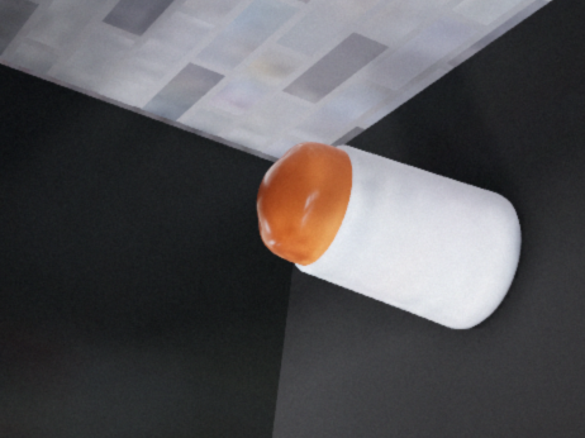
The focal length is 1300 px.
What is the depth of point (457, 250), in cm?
29.8
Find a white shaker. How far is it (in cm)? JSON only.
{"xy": [436, 257], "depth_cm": 29.7}
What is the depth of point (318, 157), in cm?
28.9
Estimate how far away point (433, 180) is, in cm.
30.4
